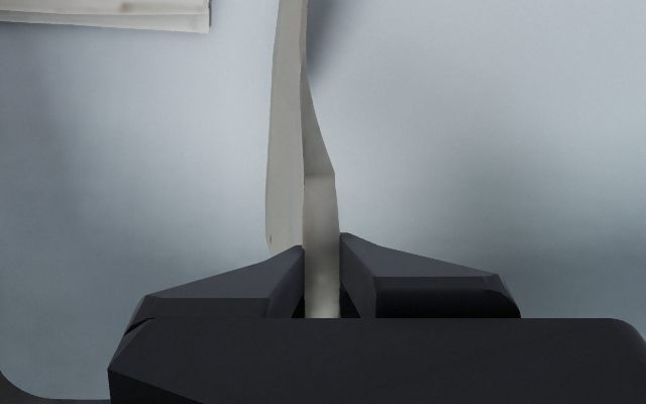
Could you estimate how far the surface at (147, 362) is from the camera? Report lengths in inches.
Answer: 3.3 inches
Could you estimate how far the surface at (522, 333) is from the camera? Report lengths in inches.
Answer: 3.5 inches
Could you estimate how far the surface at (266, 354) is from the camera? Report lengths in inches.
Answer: 3.4 inches
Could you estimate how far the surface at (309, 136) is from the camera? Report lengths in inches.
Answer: 6.2 inches
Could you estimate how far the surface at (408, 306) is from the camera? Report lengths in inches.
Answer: 3.6 inches
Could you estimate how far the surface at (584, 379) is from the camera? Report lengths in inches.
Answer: 3.1 inches
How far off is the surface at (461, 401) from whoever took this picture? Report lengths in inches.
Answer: 3.1 inches
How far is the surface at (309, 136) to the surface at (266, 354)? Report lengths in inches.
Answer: 3.2 inches
